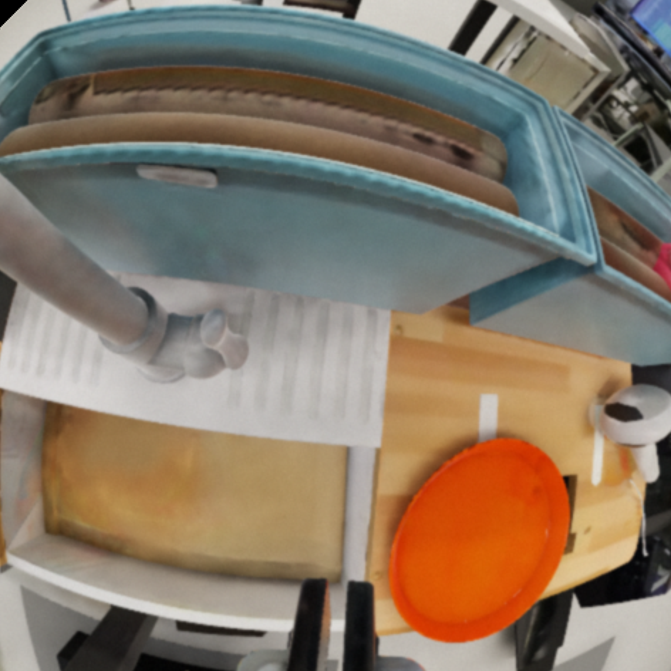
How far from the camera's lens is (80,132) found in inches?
3.48

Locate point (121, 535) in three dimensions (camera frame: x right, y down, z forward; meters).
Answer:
(-0.218, 0.190, 0.252)

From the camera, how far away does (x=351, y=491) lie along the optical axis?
0.289 meters

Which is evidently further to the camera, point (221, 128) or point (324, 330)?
point (324, 330)

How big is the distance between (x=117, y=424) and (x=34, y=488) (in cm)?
12.2

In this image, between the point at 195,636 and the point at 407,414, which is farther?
the point at 195,636

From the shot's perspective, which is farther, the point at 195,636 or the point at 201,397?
the point at 195,636

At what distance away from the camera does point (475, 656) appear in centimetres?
67.8

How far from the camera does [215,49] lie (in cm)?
11.0

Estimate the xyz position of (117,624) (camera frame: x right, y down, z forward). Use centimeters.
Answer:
(-39.3, 47.5, 34.7)

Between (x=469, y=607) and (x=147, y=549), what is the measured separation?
1.008ft

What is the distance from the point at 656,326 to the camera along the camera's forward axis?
141 millimetres

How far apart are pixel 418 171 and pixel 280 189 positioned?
0.050 meters

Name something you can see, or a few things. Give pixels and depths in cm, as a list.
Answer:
- faucet (107, 309): 11.2 cm
- white vr controller (627, 418): 23.1 cm

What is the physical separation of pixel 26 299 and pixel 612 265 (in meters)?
0.405

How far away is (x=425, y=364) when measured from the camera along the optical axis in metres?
0.256

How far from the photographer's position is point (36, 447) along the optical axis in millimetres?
238

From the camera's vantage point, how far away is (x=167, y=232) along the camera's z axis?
125mm
